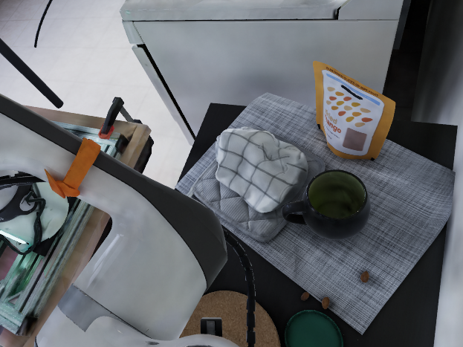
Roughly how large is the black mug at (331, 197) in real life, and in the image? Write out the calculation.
Real size ≈ 11.4 cm
Opposite edges: (315, 234), (344, 170)
Apparent size = √((344 − 315)² + (234 − 170)²) = 70 px
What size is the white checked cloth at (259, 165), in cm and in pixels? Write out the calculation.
Real size ≈ 18.4 cm
Opposite edges: (220, 134), (296, 195)
Apparent size = √((296 − 220)² + (195 − 134)²) = 97 px
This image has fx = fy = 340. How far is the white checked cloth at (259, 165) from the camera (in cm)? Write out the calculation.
Distance = focal length × real size / apparent size = 340 × 18.4 / 97 = 64.5 cm
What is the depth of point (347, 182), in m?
0.582
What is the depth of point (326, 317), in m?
0.555
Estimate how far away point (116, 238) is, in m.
0.268
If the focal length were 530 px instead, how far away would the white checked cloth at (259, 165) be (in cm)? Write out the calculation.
Distance = focal length × real size / apparent size = 530 × 18.4 / 97 = 100.5 cm
